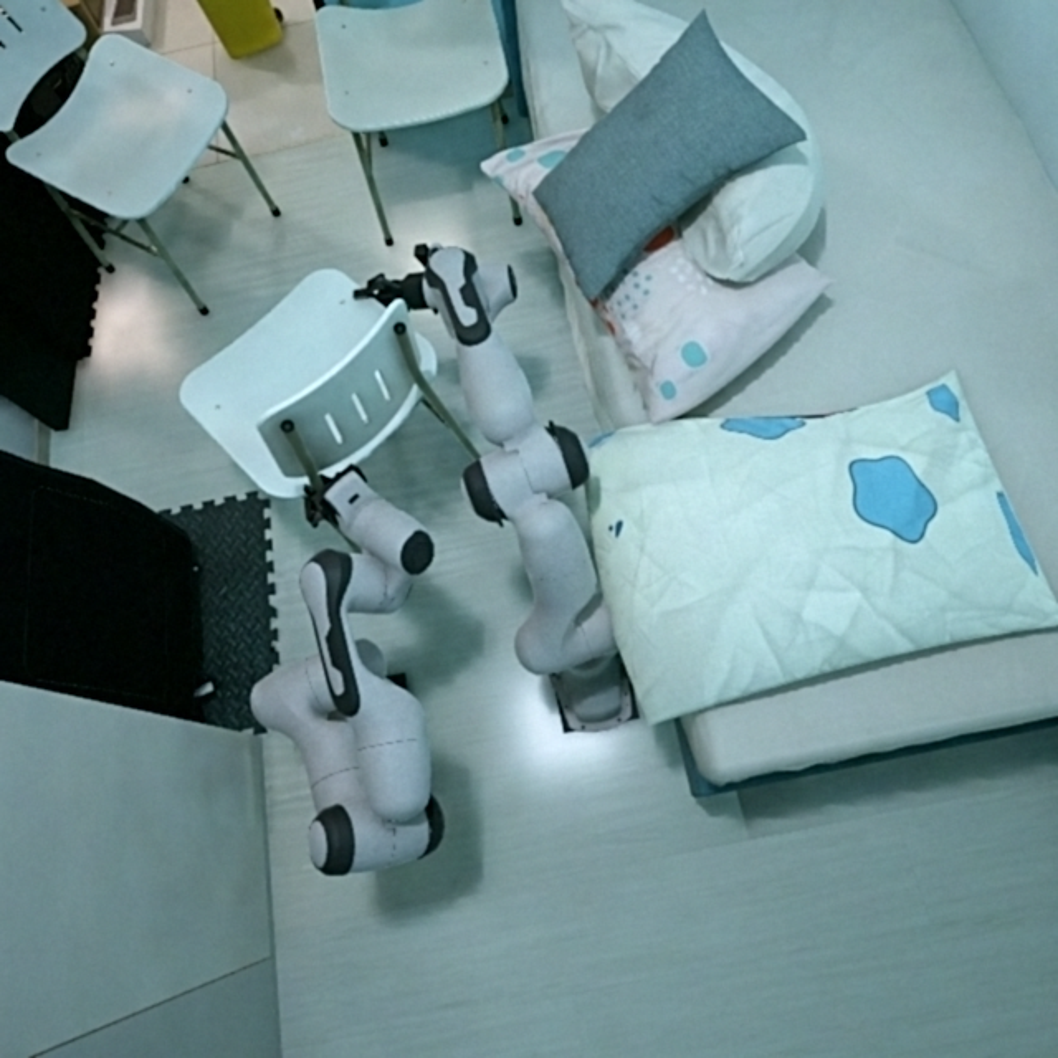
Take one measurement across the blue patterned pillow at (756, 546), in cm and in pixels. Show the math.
Physical span ≈ 66.4 cm
Opposite edges: (602, 585), (1001, 487)
Span in pixels = √((1001 - 602)² + (585 - 487)²) = 411 px
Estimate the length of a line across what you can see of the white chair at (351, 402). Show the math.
Physical span ≈ 43.0 cm
Opposite edges: (255, 482), (426, 340)
Span in pixels = √((426 - 255)² + (482 - 340)²) = 222 px
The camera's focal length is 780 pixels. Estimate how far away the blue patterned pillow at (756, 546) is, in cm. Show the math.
Distance from the camera = focal length × physical span / span in pixels = 780 × 66.4 / 411 = 126.0 cm
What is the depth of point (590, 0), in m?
1.48
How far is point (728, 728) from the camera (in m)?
1.27
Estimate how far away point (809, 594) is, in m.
1.20
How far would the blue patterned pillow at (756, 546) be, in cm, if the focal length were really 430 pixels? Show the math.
Distance from the camera = focal length × physical span / span in pixels = 430 × 66.4 / 411 = 69.5 cm
